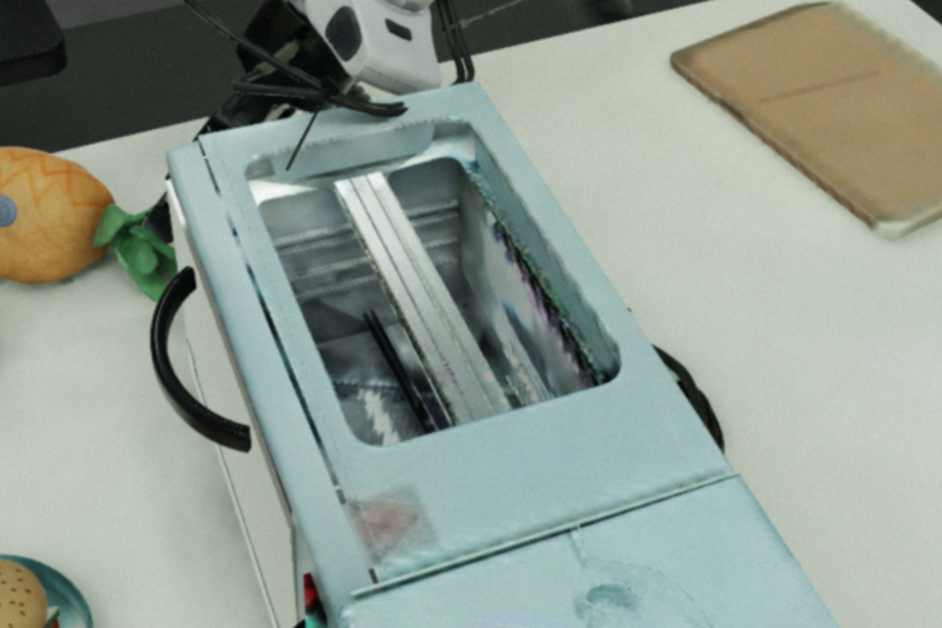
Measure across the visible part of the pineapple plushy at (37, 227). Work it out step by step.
Real size ~ 8.7 cm
Edge pixels: (23, 283), (56, 155)
Size in the image = sqrt((56 - 23)**2 + (283 - 155)**2) = 132 px
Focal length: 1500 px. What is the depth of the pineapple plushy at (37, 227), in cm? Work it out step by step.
Depth = focal length * real size / size in the image = 1500 * 8.7 / 132 = 98.9 cm
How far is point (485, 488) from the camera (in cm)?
62.6
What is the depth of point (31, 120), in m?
2.38
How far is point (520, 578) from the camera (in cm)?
58.7
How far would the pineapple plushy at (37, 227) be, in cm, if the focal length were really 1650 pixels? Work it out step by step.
Depth = focal length * real size / size in the image = 1650 * 8.7 / 132 = 108.7 cm
